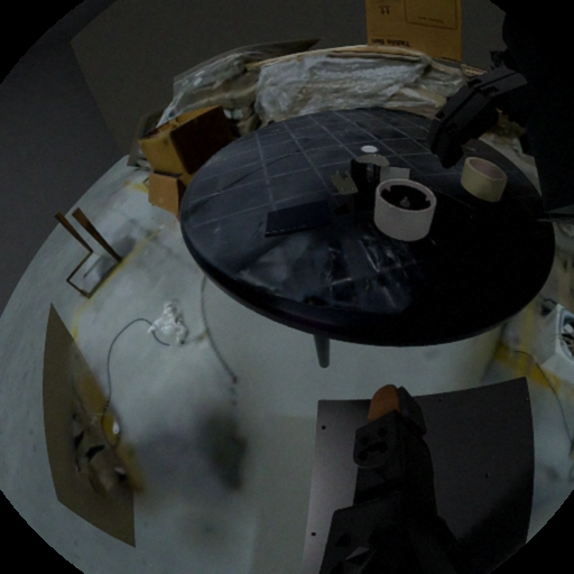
**Could you estimate how far the yellowish tape roll seen at [484, 184] is from the camera (inches)?**
12.0 inches

**How far away from the viewer does the cardboard box seen at [197, 145] sit (inches)?**
43.8 inches

**In this picture, how far from the camera is the white tape roll seen at [387, 214] (inches)?**
11.1 inches

**how much further is the brown stand seen at [98, 237] than pixel [159, 139] from the cam
Measure in inches.**
12.4 inches

**Determine whether the cardboard sheet seen at [75, 399] or pixel [353, 160] is closer to the camera.**
pixel [353, 160]

**Roughly how far is the cardboard box seen at [197, 145] from the yellowish tape roll seen at [484, 184] in the actual scene (inches)?**
51.7 inches

**Where along the depth axis is pixel [287, 294], counting from the camera (inches)?**
11.1 inches

**Could you estimate how far pixel [466, 417] is from the camera (inches)?**
14.2 inches

